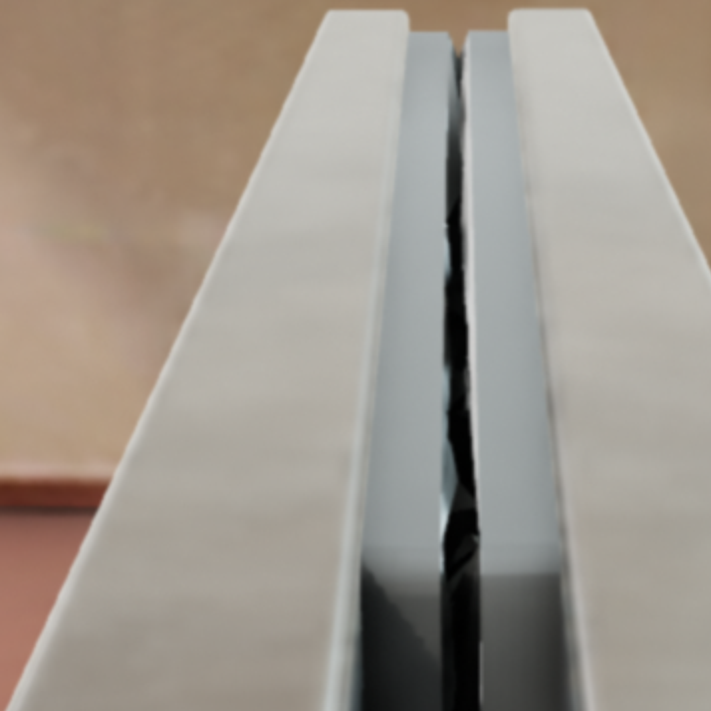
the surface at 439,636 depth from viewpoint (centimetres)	4.4
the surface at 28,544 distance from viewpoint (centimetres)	33.8
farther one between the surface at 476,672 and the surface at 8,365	surface at 8,365
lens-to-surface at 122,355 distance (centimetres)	31.7
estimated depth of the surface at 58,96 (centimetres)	28.3
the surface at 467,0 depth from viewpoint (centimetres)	26.7
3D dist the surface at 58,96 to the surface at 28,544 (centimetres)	9.3
